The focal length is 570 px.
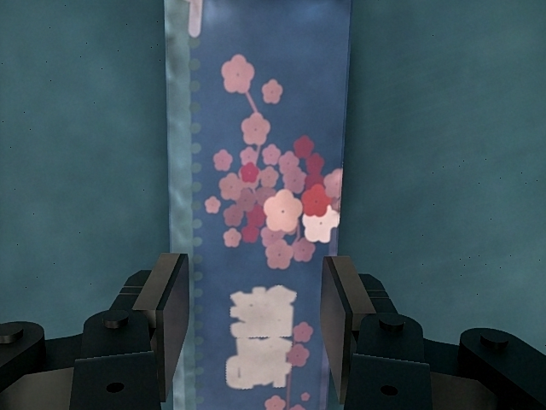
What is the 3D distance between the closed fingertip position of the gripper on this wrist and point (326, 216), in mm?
31

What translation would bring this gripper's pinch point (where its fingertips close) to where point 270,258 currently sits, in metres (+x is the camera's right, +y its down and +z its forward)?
(0.004, -0.009, 0.015)

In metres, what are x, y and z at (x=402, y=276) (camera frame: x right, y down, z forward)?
(0.048, 0.026, 0.210)

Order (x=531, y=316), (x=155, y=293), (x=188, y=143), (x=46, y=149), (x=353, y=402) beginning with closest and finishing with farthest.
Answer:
(x=353, y=402) → (x=155, y=293) → (x=188, y=143) → (x=46, y=149) → (x=531, y=316)

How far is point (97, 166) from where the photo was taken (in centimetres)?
19.5

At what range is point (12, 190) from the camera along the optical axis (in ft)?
0.644

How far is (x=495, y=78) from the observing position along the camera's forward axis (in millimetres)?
190

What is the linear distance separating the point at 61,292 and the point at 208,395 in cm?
6.9

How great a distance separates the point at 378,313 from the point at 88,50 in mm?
127

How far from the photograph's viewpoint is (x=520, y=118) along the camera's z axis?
19.4cm

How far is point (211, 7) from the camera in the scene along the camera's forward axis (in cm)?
14.7

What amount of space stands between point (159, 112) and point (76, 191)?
1.60 inches

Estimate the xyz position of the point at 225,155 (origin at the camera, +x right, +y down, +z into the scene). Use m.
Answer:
(-0.013, -0.014, 0.158)

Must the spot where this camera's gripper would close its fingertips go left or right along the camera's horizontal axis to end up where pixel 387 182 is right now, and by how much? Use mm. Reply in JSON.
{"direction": "right", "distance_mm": 45}

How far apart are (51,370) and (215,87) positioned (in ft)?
0.271

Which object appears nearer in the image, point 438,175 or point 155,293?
point 155,293

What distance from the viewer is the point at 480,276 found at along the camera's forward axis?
0.211 metres

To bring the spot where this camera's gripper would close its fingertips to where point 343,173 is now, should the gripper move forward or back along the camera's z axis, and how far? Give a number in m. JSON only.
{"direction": "forward", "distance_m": 0.046}

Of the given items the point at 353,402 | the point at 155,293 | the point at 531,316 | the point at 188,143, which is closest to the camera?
the point at 353,402

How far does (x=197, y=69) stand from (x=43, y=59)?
0.065 metres

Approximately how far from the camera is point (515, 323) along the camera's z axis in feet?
0.711

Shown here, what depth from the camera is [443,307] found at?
214mm

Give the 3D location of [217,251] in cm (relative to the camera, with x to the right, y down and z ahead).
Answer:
(-1.6, 1.4, 16.6)

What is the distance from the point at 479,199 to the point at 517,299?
43mm

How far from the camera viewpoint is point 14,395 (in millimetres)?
102

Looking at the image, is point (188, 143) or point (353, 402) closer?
point (353, 402)

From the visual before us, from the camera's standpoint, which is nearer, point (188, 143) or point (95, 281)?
point (188, 143)
